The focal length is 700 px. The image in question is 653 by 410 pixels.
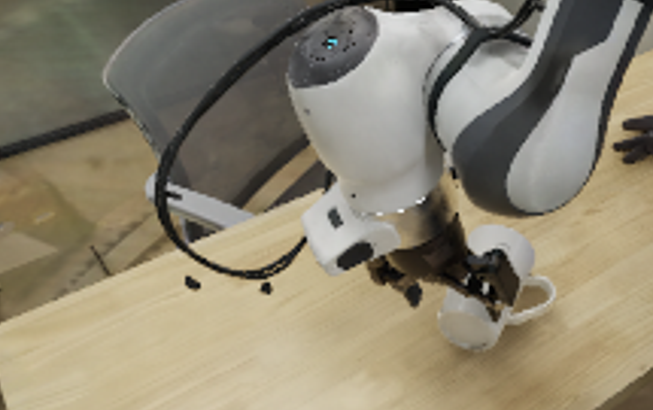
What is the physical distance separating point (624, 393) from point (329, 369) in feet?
1.040

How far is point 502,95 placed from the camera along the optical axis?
0.420 metres

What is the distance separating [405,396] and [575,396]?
177 mm

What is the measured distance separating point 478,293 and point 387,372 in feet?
0.534

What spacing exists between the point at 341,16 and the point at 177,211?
650mm

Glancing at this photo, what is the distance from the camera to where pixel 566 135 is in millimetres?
408

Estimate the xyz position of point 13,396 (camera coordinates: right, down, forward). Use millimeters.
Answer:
(-318, 204, 814)

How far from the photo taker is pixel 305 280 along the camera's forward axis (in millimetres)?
880

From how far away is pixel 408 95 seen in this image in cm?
48.0

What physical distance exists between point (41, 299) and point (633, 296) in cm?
164.3

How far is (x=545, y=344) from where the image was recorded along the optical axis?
731 mm

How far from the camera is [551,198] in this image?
1.414ft

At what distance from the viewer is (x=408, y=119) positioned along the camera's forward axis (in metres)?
0.485

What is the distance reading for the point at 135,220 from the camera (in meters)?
2.218

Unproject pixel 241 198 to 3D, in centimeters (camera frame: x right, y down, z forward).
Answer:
(-14.4, -0.8, 134.9)

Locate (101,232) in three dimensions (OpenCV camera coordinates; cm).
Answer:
(-61.7, 8.6, 219.5)

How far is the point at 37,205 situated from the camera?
7.727ft
